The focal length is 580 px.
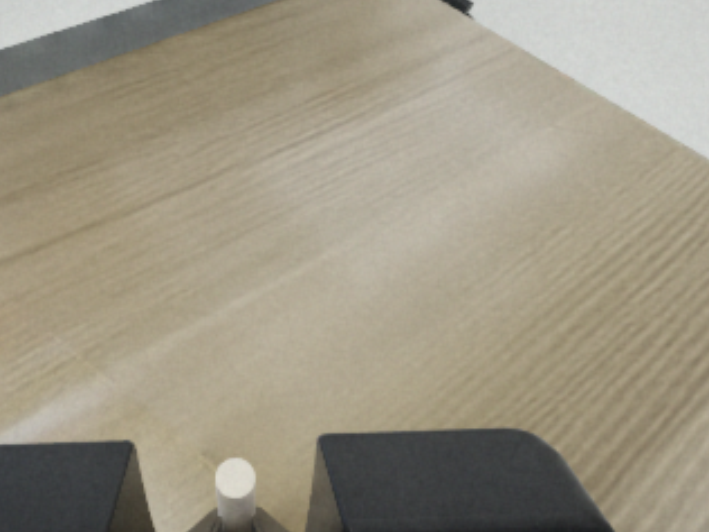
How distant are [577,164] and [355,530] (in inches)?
11.24

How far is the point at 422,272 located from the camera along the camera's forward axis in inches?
9.61

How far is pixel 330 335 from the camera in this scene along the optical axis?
21.9 cm

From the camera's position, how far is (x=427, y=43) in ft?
1.131

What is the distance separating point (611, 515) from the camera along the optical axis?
202 millimetres

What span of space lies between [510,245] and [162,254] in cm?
14.6

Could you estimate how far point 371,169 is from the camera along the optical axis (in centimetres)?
27.4

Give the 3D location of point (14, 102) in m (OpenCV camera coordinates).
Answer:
(-0.174, -0.084, 0.260)

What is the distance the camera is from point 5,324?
7.64 inches

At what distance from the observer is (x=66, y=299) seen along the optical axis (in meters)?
0.205

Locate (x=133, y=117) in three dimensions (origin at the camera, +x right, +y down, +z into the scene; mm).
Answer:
(-112, -75, 268)

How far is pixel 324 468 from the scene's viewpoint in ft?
0.158

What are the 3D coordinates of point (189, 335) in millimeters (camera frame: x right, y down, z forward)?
(-62, 25, 207)

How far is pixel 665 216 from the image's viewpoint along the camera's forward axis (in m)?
0.288

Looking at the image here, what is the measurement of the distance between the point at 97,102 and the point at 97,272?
0.108 m

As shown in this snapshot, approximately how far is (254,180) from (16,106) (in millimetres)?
130

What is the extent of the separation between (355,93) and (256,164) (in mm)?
77
